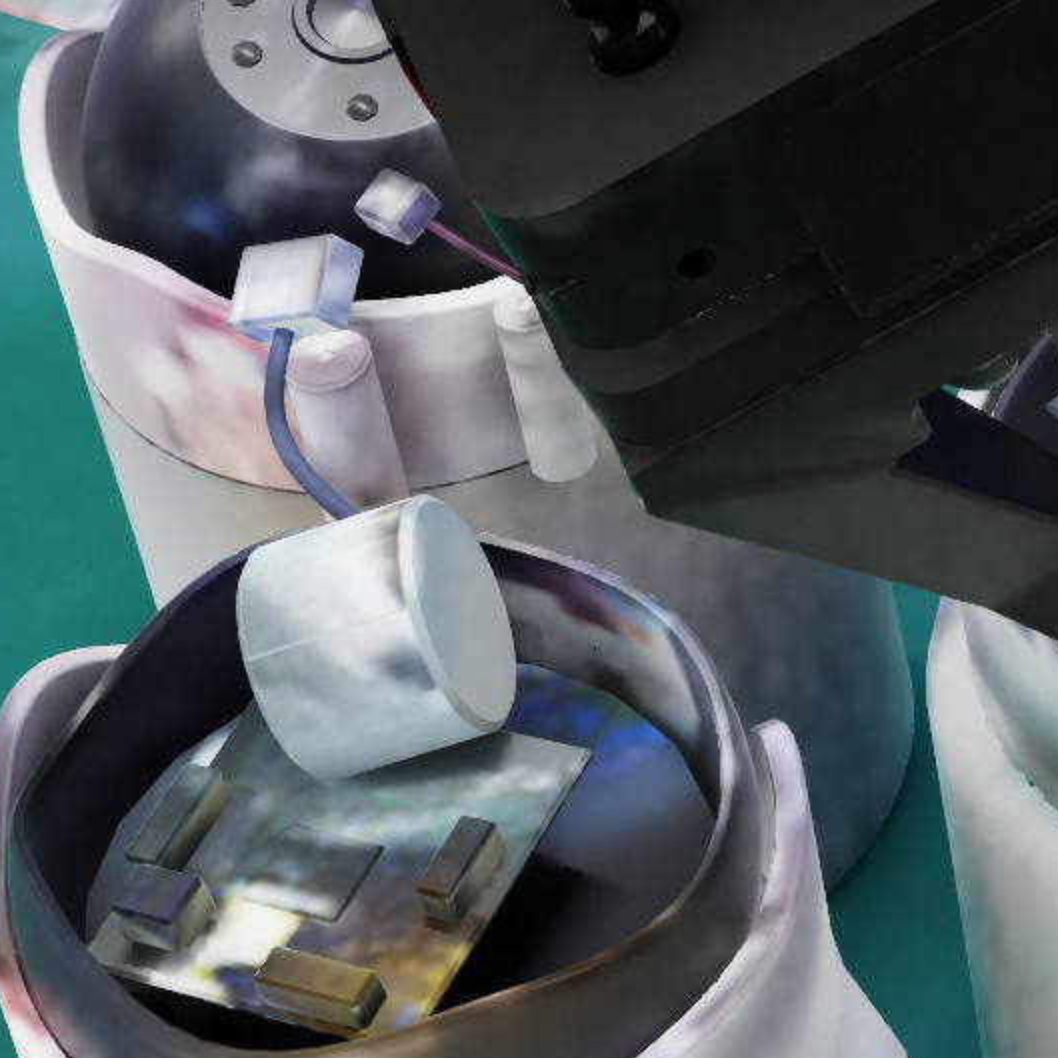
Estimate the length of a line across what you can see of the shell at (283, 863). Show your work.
Physical size ≈ 7.4 cm
Edge pixels: (18, 936), (745, 736)
Size in pixels = √((745 − 18)² + (936 − 736)²) = 754 px
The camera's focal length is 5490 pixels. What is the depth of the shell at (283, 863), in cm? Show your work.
Depth = focal length × physical size ÷ size in pixels = 5490 × 7.4 ÷ 754 = 53.9 cm
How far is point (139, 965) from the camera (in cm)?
54.0
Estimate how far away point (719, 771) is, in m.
0.557
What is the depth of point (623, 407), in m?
0.349
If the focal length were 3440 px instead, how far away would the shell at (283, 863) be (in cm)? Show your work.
Depth = focal length × physical size ÷ size in pixels = 3440 × 7.4 ÷ 754 = 33.8 cm
